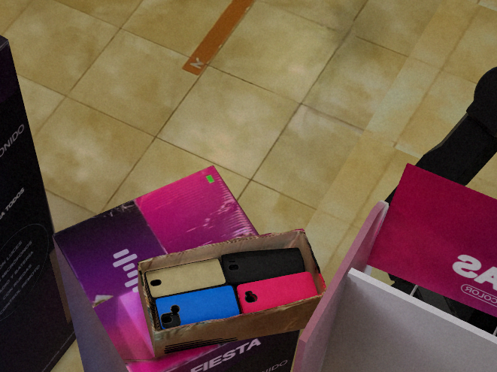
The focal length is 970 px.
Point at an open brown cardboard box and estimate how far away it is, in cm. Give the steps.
Location: (291, 316)
Opposite edges: (142, 307), (320, 274)
Apparent span = √((320 − 142)² + (307 − 274)²) = 181 px
Physical span ≈ 36.7 cm
Depth = focal length × physical span ÷ apparent span = 970 × 36.7 ÷ 181 = 196.7 cm
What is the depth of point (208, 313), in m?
1.94
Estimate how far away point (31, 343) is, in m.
2.85
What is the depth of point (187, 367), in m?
2.05
